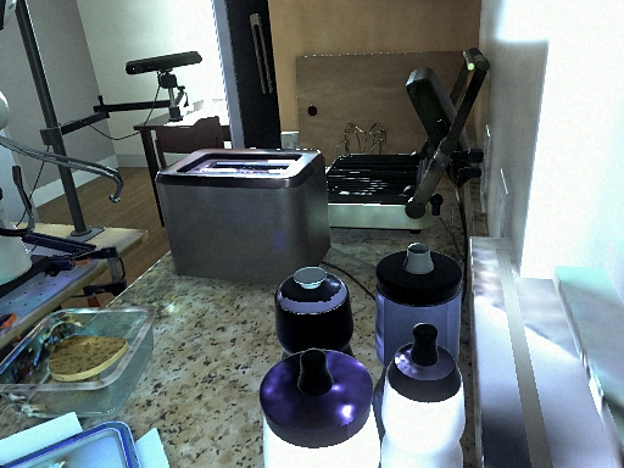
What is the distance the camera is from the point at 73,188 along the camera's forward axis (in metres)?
1.259

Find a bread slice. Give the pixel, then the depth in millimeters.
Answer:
[68, 365], 620 millimeters

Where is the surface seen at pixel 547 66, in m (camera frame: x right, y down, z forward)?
(0.163, -0.116, 0.328)

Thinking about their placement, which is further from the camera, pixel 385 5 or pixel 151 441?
pixel 385 5

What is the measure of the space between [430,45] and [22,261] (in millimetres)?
1119

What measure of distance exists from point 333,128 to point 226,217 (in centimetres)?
69.5

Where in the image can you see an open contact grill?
[354, 188]

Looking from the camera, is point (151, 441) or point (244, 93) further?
point (244, 93)

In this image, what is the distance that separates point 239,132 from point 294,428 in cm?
136.8

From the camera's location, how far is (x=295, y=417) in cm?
28.1

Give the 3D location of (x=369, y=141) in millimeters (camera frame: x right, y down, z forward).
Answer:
(163, -260, 1339)

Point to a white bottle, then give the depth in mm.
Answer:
(438,439), 310 mm

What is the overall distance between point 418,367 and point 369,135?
109.1 cm

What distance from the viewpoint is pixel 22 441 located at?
528 millimetres

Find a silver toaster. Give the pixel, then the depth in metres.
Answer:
[210, 206], 0.774 metres

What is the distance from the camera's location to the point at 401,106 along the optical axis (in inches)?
49.78

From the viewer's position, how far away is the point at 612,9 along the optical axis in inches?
12.02

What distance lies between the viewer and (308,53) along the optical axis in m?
1.359

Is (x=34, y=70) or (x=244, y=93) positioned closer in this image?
(x=34, y=70)

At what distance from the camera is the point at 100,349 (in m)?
0.651

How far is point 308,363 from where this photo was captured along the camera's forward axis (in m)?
0.289
